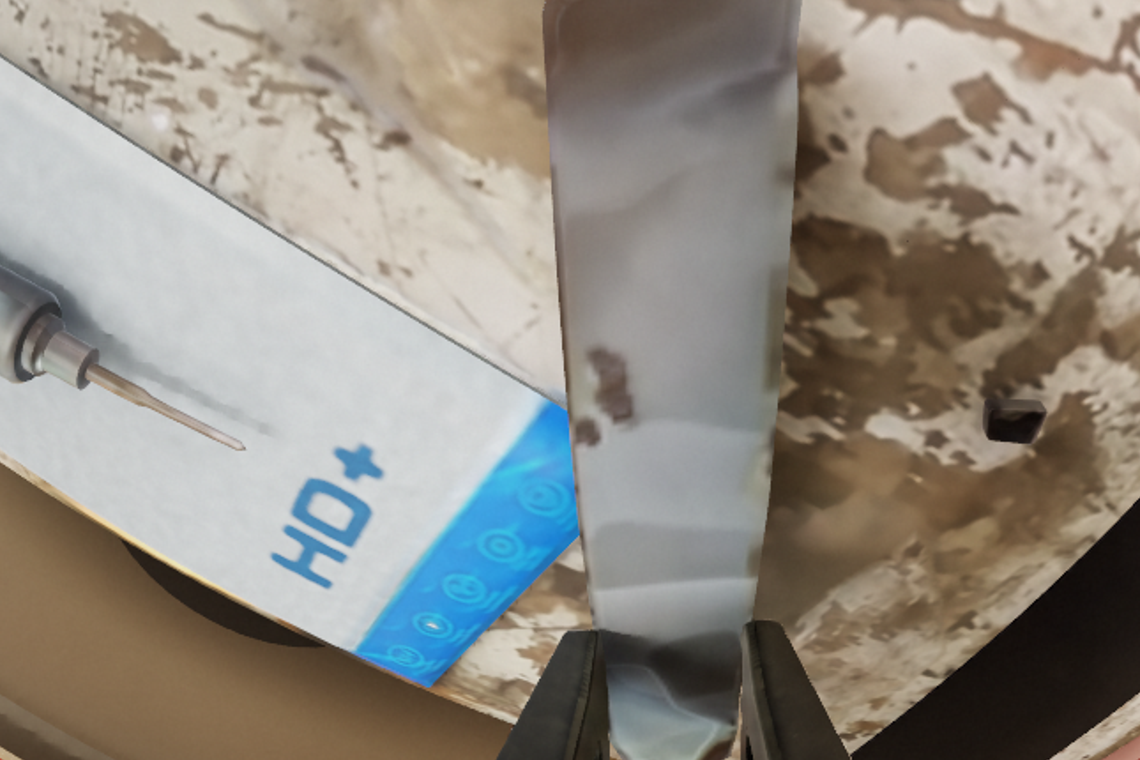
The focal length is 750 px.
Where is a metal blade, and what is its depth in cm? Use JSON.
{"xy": [672, 393], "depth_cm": 7.6}
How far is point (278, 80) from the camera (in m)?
0.086
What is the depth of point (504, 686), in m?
0.164
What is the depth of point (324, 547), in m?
0.131
